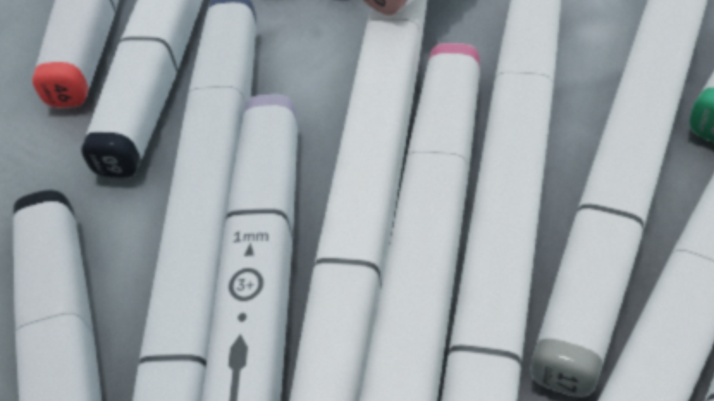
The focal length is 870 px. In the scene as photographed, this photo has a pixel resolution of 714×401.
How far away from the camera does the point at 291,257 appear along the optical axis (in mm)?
202

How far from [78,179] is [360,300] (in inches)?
3.59

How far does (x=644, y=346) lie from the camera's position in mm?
163

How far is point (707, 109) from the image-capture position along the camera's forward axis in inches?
7.98

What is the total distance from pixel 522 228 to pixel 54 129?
0.431ft

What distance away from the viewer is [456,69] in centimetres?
21.5

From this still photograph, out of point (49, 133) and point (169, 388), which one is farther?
point (49, 133)

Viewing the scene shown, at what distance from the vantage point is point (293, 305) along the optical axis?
0.194 metres

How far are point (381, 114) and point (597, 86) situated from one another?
0.060 m

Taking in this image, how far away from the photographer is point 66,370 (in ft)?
0.566

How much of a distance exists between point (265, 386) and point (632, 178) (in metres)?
0.090

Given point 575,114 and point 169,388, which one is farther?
point 575,114

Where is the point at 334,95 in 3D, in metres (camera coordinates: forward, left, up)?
(0.234, 0.006, 0.028)

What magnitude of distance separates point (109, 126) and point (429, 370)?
10.4 cm

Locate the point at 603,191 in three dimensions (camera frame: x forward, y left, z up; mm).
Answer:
(187, -53, 2)

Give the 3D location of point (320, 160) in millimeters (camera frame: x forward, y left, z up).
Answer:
(220, 9, 10)

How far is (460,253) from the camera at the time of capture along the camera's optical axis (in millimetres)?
198

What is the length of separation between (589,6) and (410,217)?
0.098m

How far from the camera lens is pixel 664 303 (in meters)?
0.169

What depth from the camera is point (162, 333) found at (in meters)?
0.176
